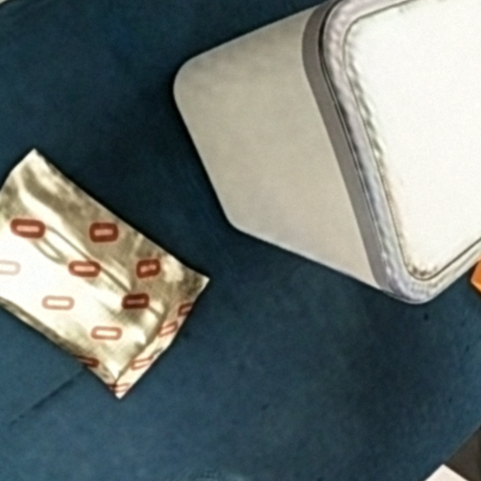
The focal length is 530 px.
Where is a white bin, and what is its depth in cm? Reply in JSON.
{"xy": [434, 65], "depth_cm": 19.2}
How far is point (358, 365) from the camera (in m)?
0.448
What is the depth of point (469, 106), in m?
0.204
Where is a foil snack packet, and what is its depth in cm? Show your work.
Position in the image: (43, 274)
Edges: (39, 331), (118, 218)
Apparent span = √((118 − 39)² + (331 − 218)²) = 138 px
True span ≈ 8.7 cm
Distance from the camera = focal length × true span / apparent span = 530 × 8.7 / 138 = 33.4 cm
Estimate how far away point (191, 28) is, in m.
0.319
